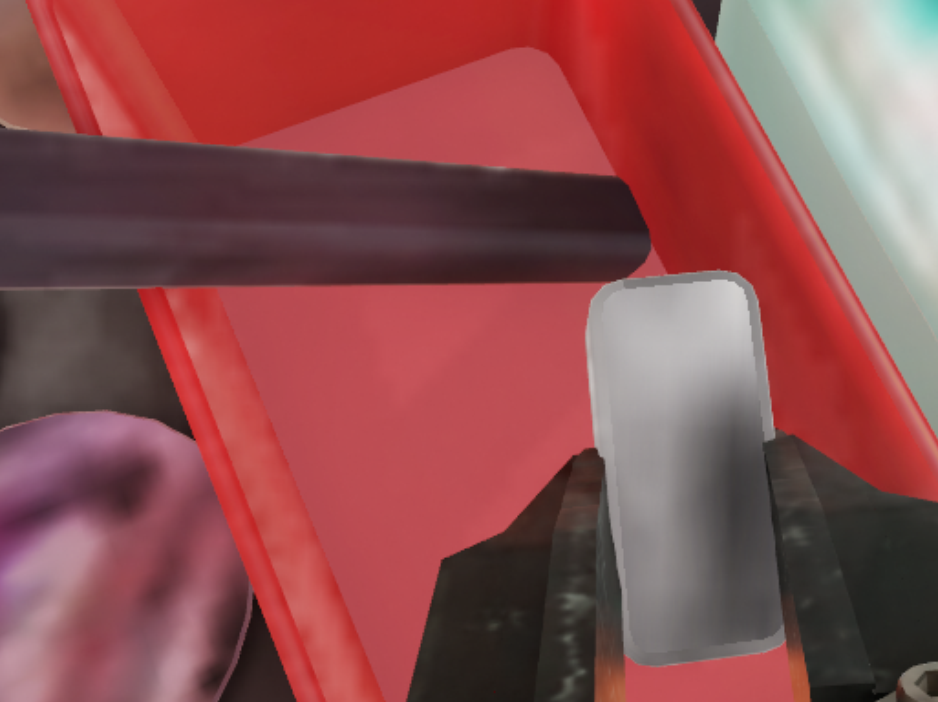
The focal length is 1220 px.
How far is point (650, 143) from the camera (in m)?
0.205
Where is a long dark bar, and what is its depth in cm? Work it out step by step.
Location: (441, 234)
Edge pixels: (284, 149), (284, 287)
Apparent span = 287 - 149 = 138 px
Real span: about 1.9 cm
Depth = focal length * real span / apparent span = 1220 * 1.9 / 138 = 16.8 cm
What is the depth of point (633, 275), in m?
0.219
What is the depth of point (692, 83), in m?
0.181
